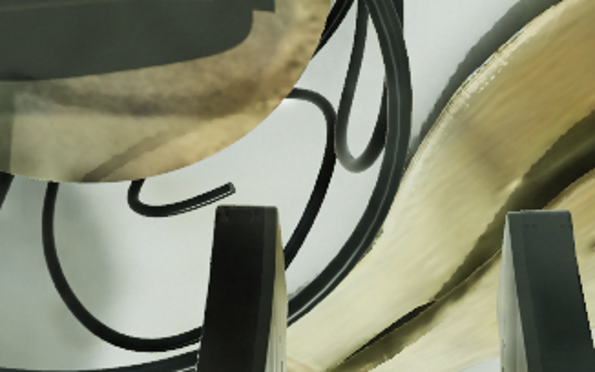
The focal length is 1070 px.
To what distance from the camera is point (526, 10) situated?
8.96 inches

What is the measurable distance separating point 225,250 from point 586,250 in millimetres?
147

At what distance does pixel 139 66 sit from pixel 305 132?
6.3 cm

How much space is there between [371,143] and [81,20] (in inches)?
2.50

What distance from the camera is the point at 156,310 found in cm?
28.8

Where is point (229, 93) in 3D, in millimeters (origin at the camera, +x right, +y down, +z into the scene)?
(-13, -17, 199)

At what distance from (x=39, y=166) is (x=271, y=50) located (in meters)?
0.05

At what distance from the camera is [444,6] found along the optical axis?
9.00 inches

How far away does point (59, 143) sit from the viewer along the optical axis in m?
0.21

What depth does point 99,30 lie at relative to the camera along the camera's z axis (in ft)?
0.63

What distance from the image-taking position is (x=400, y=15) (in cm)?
14.8

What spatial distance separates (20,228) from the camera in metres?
0.27

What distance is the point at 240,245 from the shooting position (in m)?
0.12

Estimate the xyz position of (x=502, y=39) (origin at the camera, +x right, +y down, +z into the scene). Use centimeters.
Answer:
(4.5, -3.3, 23.2)

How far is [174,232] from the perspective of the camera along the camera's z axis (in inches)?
10.69

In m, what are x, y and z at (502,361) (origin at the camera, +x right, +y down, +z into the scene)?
(0.024, 0.020, 0.123)

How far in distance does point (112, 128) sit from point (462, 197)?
0.291 feet

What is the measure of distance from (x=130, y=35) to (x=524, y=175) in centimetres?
10.2
